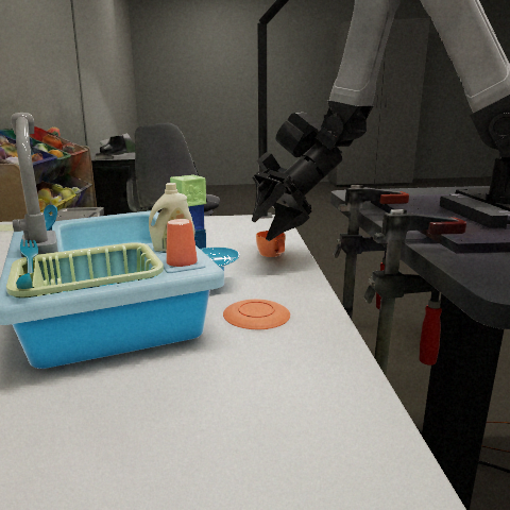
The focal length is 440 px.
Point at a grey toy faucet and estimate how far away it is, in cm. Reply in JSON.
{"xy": [48, 242], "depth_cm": 63.5}
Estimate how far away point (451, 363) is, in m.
0.710
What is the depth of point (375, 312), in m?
2.100
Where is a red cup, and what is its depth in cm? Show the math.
Pixel: (182, 249)
Edge pixels: (181, 218), (181, 266)
Span in pixels = 266 - 218 = 48 px
Real span ≈ 6.1 cm
Depth = focal length * real span / span in pixels = 440 * 6.1 / 48 = 55.9 cm
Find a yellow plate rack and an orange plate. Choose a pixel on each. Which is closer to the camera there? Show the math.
Yellow plate rack: pixel (154, 271), depth ≈ 53.1 cm
Orange plate: pixel (249, 319), depth ≈ 61.4 cm
Depths: 53.1 < 61.4
Closer: yellow plate rack
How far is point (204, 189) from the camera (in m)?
0.890
